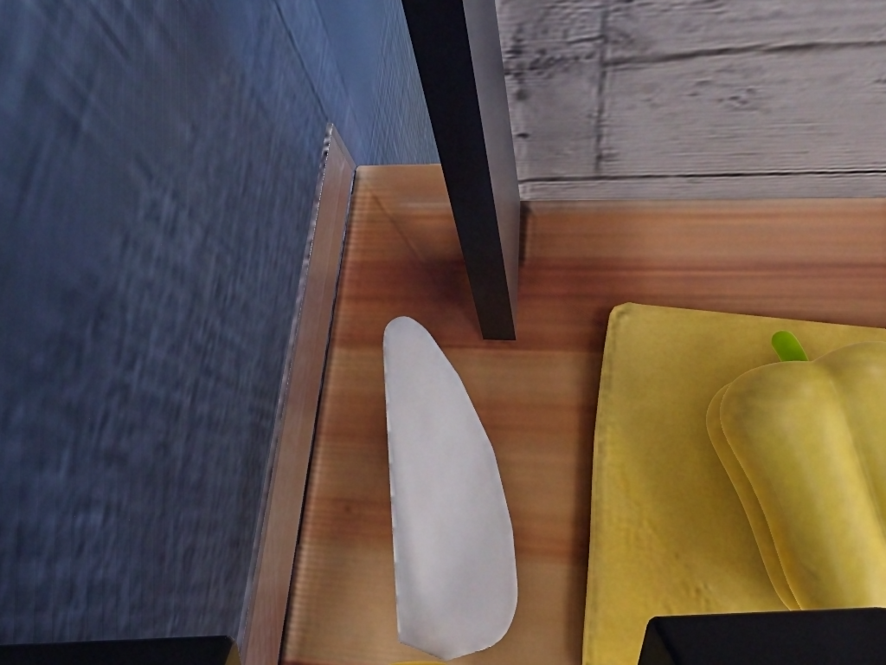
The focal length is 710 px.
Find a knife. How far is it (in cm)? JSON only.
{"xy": [438, 555], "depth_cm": 15.1}
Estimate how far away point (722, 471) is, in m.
0.185
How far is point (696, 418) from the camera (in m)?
0.189
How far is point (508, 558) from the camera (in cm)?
15.1
